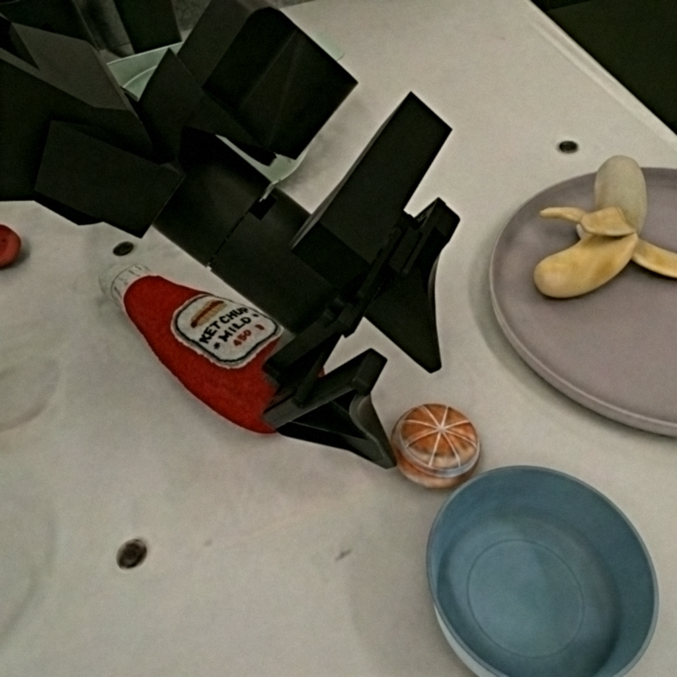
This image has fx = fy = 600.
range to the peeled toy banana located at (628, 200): 45.7 cm
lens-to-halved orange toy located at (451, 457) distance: 36.7 cm
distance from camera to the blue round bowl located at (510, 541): 36.4 cm
